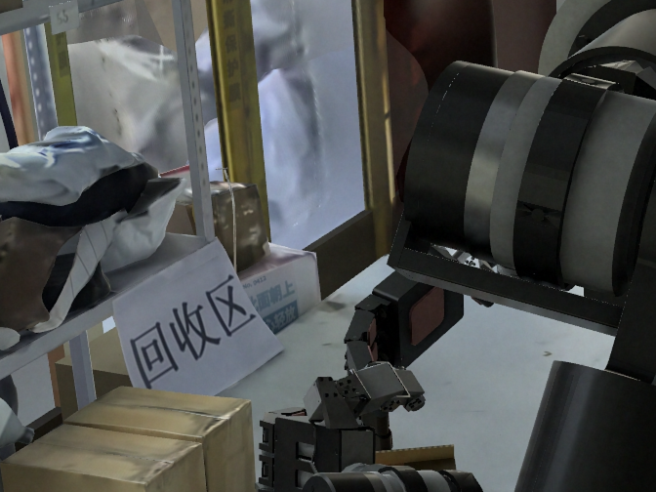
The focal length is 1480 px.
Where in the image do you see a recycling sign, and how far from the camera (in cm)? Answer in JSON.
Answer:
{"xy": [206, 319], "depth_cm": 224.1}

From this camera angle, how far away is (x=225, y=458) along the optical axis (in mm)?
1775

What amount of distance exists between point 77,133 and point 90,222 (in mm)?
130

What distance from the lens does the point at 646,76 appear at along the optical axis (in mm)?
983

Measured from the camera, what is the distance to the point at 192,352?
2198mm

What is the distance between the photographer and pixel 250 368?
2257 mm

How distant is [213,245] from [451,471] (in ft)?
3.780

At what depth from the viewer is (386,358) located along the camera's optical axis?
5.709 feet

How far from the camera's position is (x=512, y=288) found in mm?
917

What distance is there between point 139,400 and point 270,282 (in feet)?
2.005

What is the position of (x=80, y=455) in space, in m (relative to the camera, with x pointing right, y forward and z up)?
(-0.283, 1.713, -0.240)

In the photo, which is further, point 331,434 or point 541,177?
point 331,434

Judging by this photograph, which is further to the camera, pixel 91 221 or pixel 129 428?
pixel 91 221

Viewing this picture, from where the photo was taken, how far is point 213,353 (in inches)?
87.60

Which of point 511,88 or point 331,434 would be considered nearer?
point 511,88

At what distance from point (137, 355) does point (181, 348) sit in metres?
0.092

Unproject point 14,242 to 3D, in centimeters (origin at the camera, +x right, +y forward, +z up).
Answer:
(-41.5, 197.8, 0.5)

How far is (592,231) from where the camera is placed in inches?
34.70
